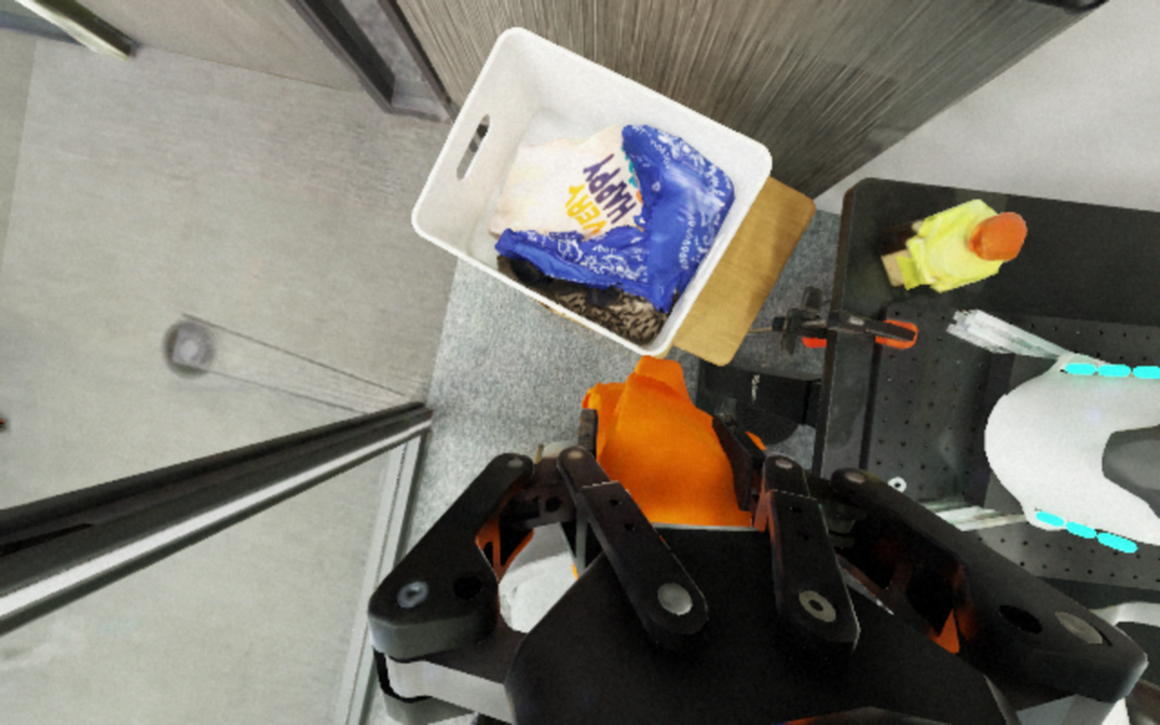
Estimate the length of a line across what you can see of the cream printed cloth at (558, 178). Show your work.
True span ≈ 12.7 cm
Opposite edges: (552, 141), (567, 230)
Span in the image = √((567 − 552)² + (230 − 141)²) = 90 px
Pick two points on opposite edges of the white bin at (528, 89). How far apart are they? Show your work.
True span ≈ 40.1 cm
Opposite edges: (455, 122), (719, 258)
Span in the image = √((719 − 455)² + (258 − 122)²) = 297 px
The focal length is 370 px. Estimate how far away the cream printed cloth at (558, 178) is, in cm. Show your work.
Depth = focal length × true span / span in the image = 370 × 12.7 / 90 = 52.2 cm
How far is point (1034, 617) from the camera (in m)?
0.07
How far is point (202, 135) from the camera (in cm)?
133.3
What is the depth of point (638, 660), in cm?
6.2
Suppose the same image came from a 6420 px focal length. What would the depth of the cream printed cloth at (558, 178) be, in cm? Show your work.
Depth = focal length × true span / span in the image = 6420 × 12.7 / 90 = 905.9 cm
